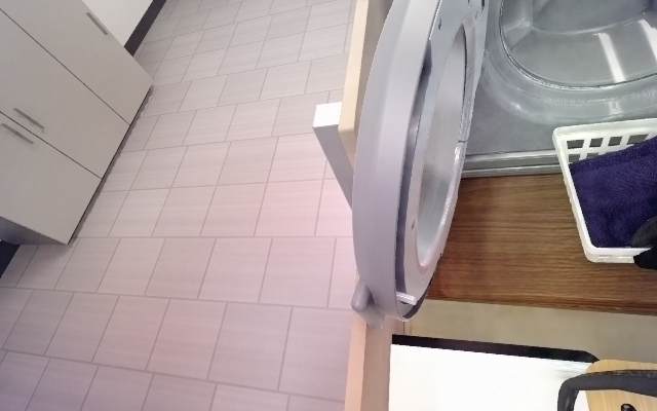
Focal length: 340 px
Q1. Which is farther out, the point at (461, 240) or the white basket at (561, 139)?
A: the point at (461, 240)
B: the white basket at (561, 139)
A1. A

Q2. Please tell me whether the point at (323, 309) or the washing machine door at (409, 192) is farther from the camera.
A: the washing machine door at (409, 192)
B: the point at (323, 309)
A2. B

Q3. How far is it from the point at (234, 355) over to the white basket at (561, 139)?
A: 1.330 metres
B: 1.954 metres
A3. A

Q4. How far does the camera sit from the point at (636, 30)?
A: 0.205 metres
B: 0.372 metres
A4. B

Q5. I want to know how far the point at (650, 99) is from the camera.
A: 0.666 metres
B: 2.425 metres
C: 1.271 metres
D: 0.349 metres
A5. D

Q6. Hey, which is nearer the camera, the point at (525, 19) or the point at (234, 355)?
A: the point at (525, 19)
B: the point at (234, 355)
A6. A

